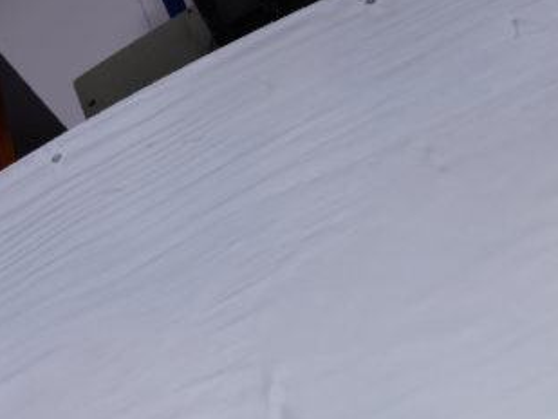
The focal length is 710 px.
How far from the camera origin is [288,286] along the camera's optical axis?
16.7cm

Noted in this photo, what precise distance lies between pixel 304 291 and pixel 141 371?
4.5 centimetres

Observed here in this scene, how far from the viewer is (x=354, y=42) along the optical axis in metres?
0.20

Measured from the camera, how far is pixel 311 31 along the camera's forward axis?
20.5 cm

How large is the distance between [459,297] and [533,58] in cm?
7.1

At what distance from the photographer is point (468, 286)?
154 millimetres

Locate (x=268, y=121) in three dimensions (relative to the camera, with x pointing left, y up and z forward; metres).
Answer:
(0.003, 0.024, 0.193)

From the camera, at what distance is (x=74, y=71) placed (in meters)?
1.50

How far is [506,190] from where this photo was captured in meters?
0.16

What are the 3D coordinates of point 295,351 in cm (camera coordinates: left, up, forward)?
(-0.3, -3.2, 15.9)

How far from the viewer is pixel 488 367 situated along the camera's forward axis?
0.471 ft

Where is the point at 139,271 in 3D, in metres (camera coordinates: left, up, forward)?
(0.036, -0.016, 0.182)

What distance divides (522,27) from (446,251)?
71mm

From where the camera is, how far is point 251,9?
77.9 centimetres

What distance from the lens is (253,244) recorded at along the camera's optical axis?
176 mm
